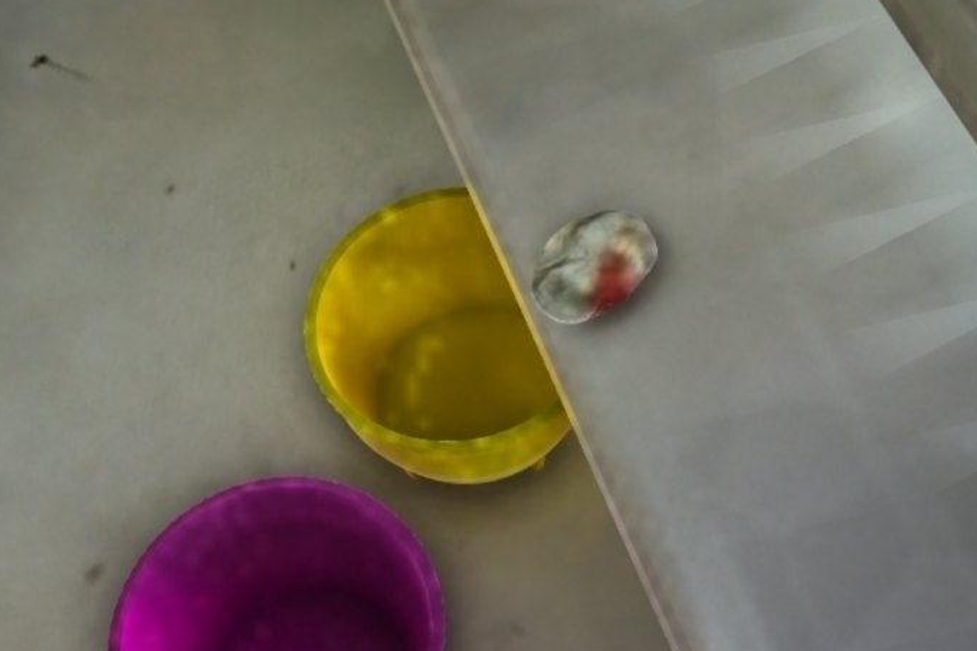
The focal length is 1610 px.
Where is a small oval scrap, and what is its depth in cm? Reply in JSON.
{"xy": [583, 261], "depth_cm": 26.4}
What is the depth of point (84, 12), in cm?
41.0
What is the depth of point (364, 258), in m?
0.326
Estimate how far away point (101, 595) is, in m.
0.324
